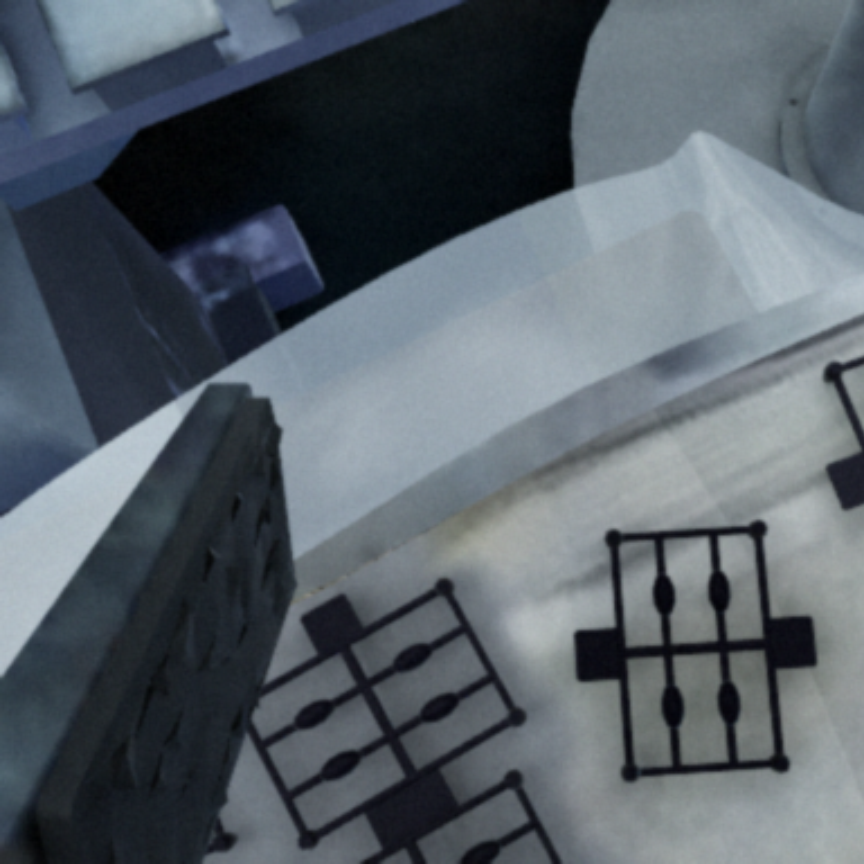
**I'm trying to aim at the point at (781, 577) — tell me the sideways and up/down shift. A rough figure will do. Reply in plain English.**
Jog 5 cm right and 13 cm down.

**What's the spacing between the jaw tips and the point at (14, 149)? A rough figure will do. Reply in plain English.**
About 14 cm from the point at (14, 149).

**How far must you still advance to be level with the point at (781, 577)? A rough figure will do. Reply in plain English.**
About 16 cm, forward only.

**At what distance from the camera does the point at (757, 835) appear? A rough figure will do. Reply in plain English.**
Maybe 31 cm.

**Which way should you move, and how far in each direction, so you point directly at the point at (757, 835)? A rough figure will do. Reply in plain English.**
Translate 5 cm right and 18 cm down.

